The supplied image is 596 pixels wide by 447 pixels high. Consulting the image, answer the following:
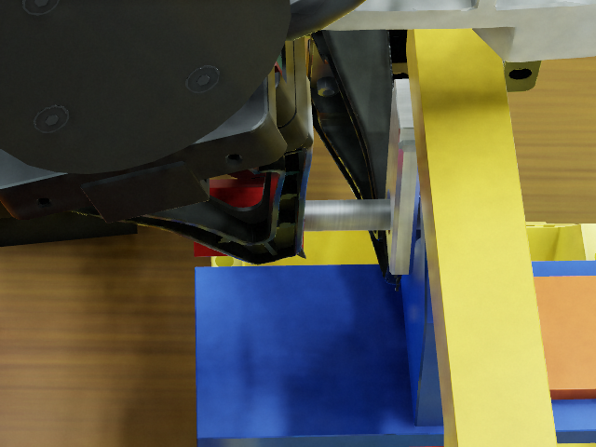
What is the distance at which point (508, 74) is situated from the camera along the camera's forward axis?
0.660m

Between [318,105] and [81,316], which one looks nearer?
[318,105]

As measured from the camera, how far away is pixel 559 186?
827 millimetres

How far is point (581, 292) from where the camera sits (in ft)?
2.033

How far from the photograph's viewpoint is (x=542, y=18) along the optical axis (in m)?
0.482

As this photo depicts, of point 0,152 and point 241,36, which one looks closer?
point 241,36

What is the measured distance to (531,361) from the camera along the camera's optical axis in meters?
0.459

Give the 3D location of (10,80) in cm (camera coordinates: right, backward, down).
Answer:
(-4.7, -36.2, -2.3)

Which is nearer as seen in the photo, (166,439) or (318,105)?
(318,105)

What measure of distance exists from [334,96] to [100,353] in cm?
16.8

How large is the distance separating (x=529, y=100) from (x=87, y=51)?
1.670 ft

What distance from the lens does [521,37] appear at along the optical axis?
0.487 metres

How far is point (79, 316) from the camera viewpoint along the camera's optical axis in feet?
2.560

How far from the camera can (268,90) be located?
1.514 feet

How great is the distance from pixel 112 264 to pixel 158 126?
41.7 centimetres

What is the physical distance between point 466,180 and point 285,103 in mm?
47

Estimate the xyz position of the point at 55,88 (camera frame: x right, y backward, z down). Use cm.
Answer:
(-4.0, -36.7, -2.2)

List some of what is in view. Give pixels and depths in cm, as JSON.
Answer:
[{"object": "yellow stand", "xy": [476, 196], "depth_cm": 49.0}]
